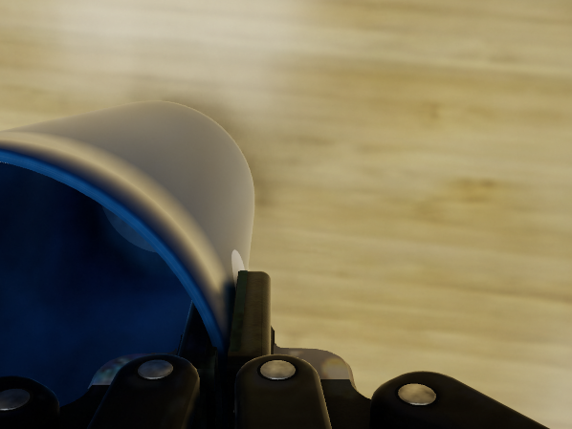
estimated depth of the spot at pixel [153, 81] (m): 0.24
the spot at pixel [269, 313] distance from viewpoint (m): 0.13
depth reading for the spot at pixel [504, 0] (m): 0.22
